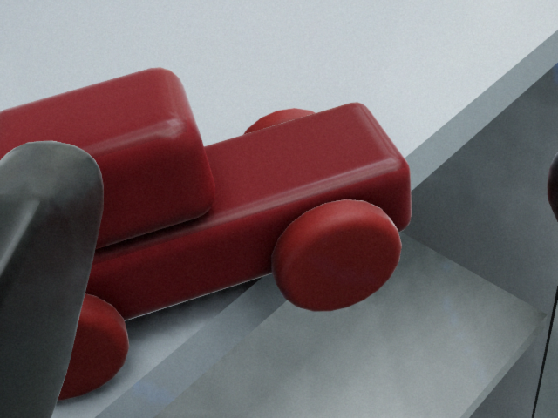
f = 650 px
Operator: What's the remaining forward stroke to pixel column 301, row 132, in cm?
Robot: 7.2 cm or so.
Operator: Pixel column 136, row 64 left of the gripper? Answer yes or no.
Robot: yes
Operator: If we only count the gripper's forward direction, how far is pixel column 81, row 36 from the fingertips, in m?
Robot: Something like 0.239 m.
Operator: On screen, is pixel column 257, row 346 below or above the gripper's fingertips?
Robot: Pixel column 257, row 346 appears below the gripper's fingertips in the frame.
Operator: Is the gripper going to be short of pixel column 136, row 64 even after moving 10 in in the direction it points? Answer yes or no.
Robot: no
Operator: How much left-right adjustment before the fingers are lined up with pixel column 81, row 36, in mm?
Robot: My estimate is 102 mm left.
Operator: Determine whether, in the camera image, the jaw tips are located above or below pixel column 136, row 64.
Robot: The jaw tips appear below pixel column 136, row 64 in the camera image.
